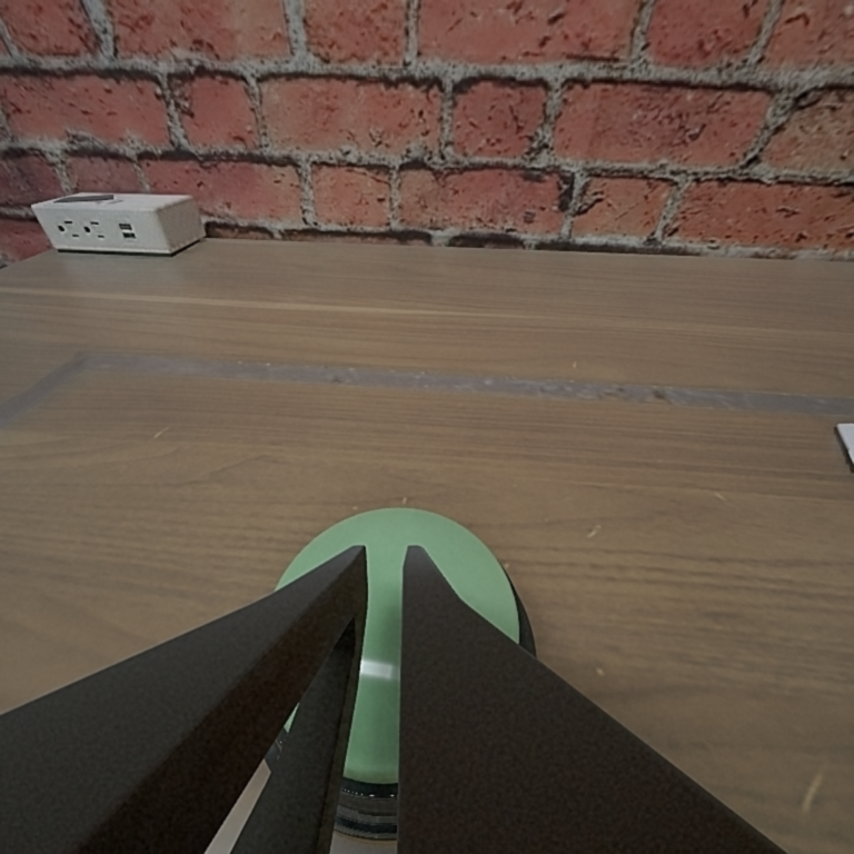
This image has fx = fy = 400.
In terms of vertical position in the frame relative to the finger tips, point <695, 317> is further up.
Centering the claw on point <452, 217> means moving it 1.4 inches to the right and 6.1 inches up.
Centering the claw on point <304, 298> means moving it 3.9 inches to the left and 2.5 inches up.
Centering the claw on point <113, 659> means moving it 3.8 inches to the left and 2.3 inches down.
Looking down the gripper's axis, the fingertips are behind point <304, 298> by 11.5 inches.
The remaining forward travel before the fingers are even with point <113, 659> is 1.3 inches.
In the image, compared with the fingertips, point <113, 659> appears lower.
